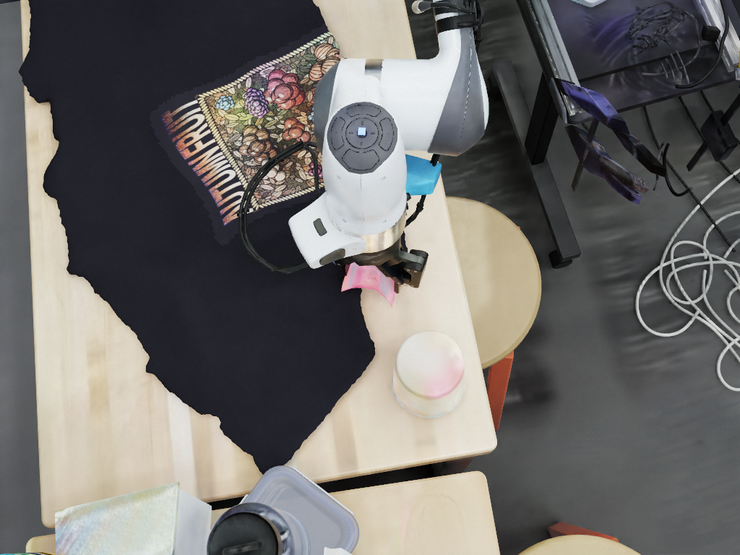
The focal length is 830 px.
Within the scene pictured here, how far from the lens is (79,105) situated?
1229 mm

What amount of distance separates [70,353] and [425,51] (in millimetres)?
1554

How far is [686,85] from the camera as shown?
1.29 meters

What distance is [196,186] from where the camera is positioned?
3.869 feet

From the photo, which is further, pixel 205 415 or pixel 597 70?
pixel 597 70

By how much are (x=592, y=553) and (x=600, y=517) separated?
2.221 feet

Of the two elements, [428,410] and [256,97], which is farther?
[256,97]

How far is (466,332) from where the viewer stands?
1.11m

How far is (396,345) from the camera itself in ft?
3.64

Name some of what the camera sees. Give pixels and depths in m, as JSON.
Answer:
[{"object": "off-white cup", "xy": [428, 393], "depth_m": 0.969}]

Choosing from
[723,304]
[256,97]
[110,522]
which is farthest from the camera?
[723,304]

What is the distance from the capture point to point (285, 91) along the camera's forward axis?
4.015 ft

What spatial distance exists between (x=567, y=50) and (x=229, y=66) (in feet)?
1.80

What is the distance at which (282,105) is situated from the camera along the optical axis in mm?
1217

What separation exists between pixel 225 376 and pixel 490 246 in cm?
58.0

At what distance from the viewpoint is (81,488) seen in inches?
42.27

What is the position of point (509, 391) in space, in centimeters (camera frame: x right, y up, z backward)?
(34.7, -28.2, -204.7)

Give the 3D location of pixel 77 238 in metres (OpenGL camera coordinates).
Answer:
(-0.414, 0.056, -1.170)
